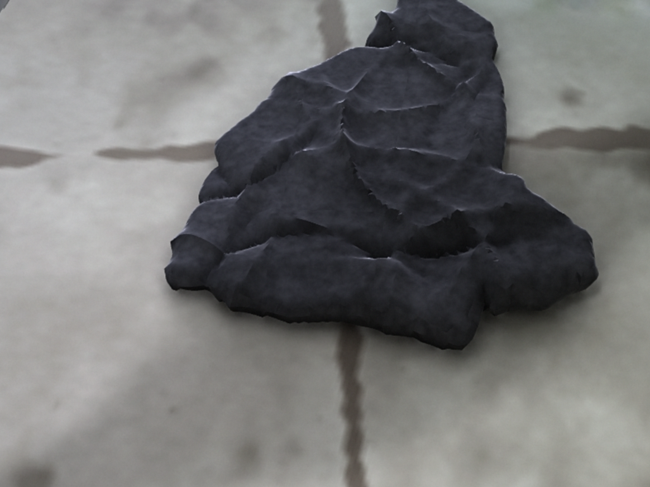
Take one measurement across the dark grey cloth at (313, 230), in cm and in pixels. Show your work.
Actual span ≈ 14.7 cm
Opposite edges: (190, 290), (505, 138)
Span in the image = √((505 - 190)² + (290 - 138)²) = 350 px
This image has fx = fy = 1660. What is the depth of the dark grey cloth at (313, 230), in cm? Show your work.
Depth = focal length · actual span / span in the image = 1660 · 14.7 / 350 = 69.7 cm
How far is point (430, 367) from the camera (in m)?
0.63
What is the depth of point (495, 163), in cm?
68.0
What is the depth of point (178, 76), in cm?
73.6
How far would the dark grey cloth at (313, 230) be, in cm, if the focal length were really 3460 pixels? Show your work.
Depth = focal length · actual span / span in the image = 3460 · 14.7 / 350 = 145.3 cm
